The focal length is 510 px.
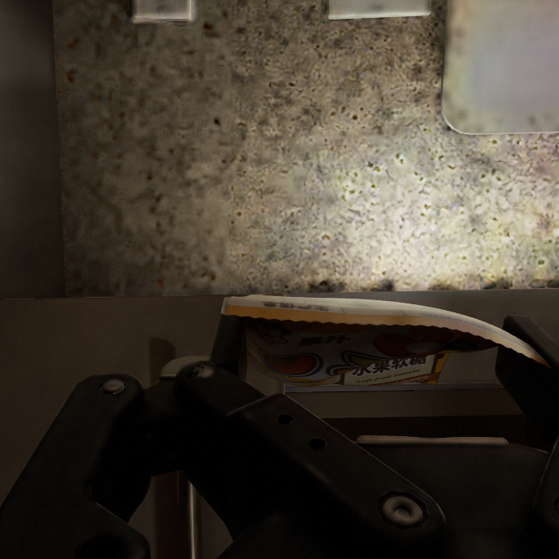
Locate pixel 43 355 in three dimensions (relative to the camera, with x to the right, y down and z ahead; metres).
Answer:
(-0.134, 0.044, 0.292)

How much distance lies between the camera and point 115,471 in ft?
0.351

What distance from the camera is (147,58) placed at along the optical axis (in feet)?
1.984

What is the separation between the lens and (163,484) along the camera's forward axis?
28.6 centimetres

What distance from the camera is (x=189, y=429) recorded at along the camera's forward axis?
0.110 metres

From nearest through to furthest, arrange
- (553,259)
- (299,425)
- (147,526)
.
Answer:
(299,425) → (147,526) → (553,259)

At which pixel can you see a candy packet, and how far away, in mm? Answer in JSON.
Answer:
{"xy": [306, 351], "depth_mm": 156}

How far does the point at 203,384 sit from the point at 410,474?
0.046 meters

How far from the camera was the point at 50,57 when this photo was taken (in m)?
0.639

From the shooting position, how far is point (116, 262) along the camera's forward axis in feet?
1.963

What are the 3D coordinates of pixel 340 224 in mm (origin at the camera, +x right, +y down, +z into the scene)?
(71, -62, 585)

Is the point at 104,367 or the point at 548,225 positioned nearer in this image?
the point at 104,367

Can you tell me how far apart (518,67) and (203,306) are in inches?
18.95

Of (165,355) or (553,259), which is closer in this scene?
(165,355)

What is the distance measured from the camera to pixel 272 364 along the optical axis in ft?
0.542

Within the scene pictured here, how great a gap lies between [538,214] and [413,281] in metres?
0.161

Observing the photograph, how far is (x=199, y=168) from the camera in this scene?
1.958ft

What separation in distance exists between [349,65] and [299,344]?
1.709 feet
